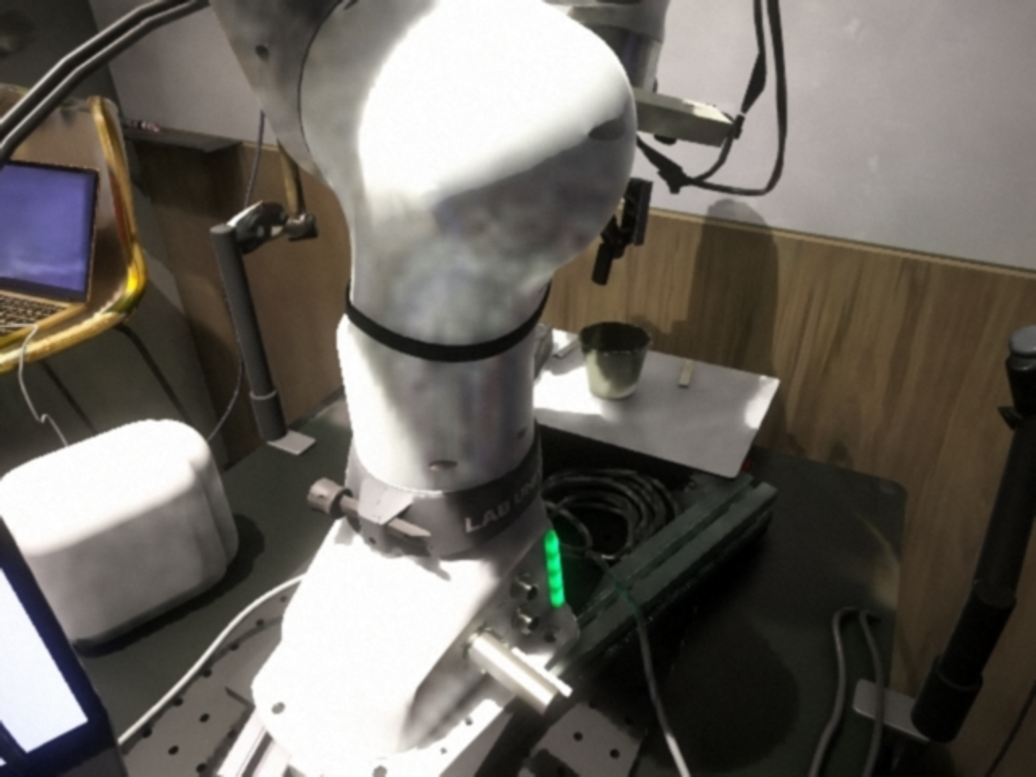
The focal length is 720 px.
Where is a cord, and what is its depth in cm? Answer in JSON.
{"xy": [868, 768], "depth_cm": 43.4}
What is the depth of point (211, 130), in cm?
134.2
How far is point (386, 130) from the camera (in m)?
0.253
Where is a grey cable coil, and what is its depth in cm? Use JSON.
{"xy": [570, 478], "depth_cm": 64.9}
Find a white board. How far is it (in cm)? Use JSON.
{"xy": [688, 405], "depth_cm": 71.5}
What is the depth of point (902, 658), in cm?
108.2
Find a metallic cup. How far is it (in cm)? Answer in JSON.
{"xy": [612, 379], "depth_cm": 70.1}
